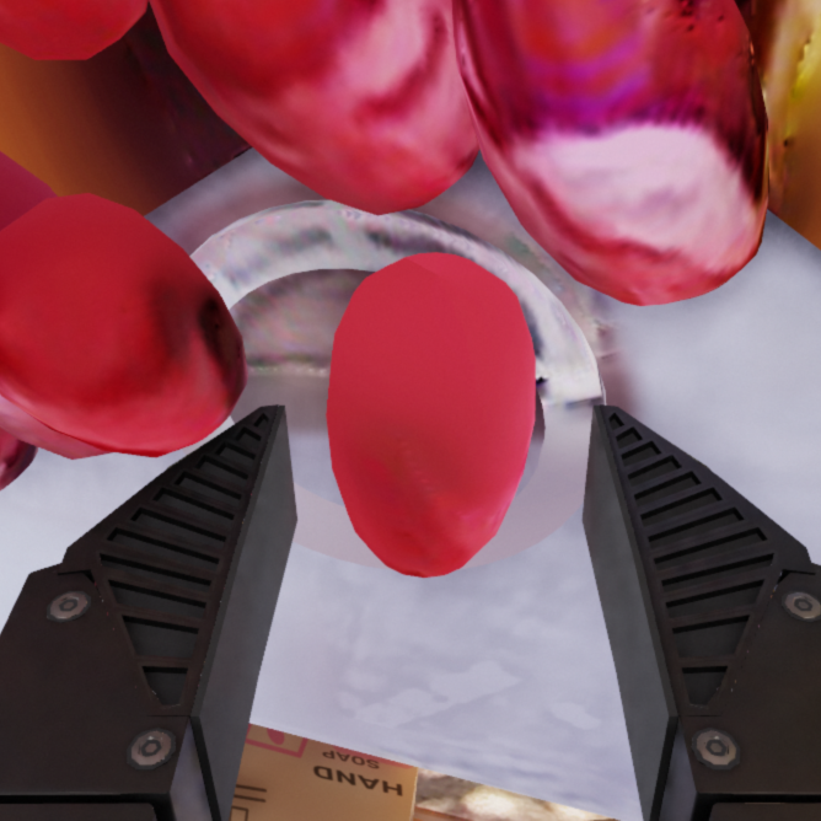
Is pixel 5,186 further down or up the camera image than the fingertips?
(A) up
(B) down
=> A
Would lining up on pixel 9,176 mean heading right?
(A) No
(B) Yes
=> A
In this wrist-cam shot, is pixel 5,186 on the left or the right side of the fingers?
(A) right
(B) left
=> B
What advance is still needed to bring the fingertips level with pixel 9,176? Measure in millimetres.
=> 12 millimetres
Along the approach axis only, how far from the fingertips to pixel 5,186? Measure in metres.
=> 0.009 metres
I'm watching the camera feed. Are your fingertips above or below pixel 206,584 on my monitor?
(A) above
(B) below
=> A
